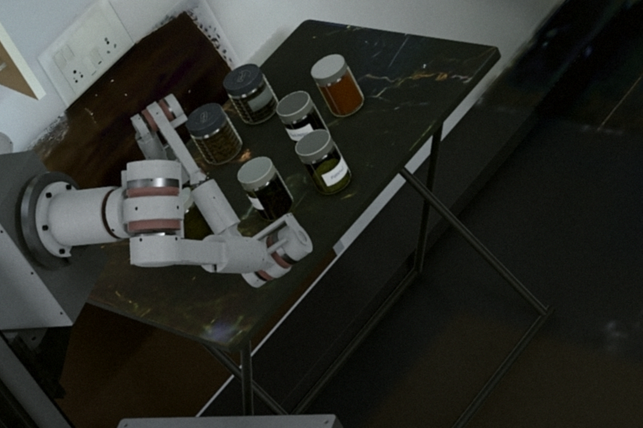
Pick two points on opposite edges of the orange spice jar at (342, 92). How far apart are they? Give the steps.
True span ≈ 7.6 cm
Opposite edges: (326, 102), (357, 85)
Span in pixels = √((357 - 326)² + (102 - 85)²) = 35 px
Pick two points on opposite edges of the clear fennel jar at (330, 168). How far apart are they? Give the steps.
True span ≈ 7.6 cm
Opposite edges: (311, 179), (344, 162)
Span in pixels = √((344 - 311)² + (179 - 162)²) = 37 px
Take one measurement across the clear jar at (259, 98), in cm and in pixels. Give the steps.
True span ≈ 8.9 cm
Opposite edges: (238, 112), (273, 91)
Span in pixels = √((273 - 238)² + (112 - 91)²) = 41 px
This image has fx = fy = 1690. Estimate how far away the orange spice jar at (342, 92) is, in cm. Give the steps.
Distance = focal length · true span / span in pixels = 1690 · 7.6 / 35 = 367.0 cm
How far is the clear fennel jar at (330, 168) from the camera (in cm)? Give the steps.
Distance = focal length · true span / span in pixels = 1690 · 7.6 / 37 = 347.1 cm
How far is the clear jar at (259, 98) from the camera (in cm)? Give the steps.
Distance = focal length · true span / span in pixels = 1690 · 8.9 / 41 = 366.9 cm
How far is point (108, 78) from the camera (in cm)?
383.3
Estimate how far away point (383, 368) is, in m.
4.137
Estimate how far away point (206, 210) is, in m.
3.157
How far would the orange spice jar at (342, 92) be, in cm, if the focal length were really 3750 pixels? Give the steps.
Distance = focal length · true span / span in pixels = 3750 · 7.6 / 35 = 814.3 cm
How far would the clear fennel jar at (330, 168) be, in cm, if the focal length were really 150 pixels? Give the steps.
Distance = focal length · true span / span in pixels = 150 · 7.6 / 37 = 30.8 cm
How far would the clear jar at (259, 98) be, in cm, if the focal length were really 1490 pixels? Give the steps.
Distance = focal length · true span / span in pixels = 1490 · 8.9 / 41 = 323.4 cm
